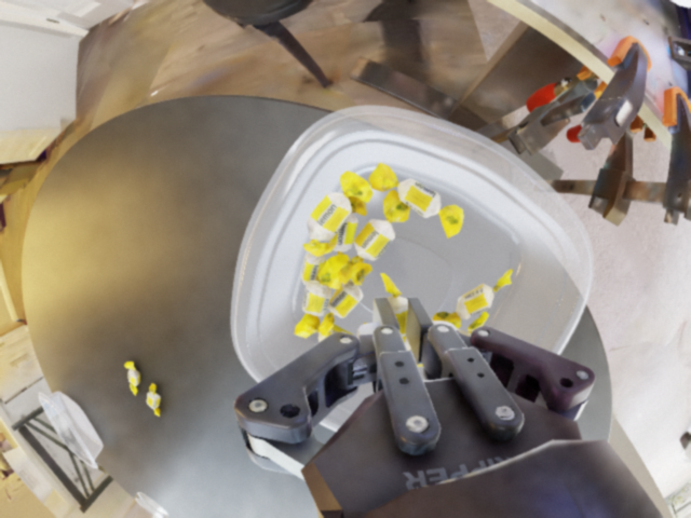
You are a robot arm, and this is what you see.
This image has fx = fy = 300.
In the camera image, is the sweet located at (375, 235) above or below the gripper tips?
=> above
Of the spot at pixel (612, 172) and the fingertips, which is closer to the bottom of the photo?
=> the fingertips
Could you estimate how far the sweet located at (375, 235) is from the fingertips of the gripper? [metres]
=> 0.046
